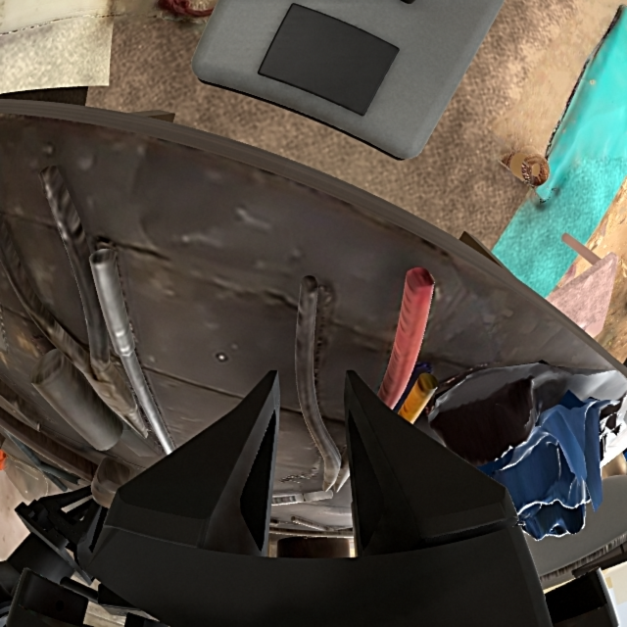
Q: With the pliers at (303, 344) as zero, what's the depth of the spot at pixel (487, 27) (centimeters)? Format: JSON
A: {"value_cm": 22.2}
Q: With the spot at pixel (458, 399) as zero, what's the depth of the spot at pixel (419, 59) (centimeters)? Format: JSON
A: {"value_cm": 24.4}
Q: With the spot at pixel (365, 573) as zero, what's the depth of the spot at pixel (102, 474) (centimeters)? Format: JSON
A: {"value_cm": 14.0}
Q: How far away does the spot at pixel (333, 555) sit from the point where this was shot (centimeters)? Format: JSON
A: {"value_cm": 30.1}
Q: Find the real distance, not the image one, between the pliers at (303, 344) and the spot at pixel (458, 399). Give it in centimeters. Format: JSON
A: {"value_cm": 8.8}
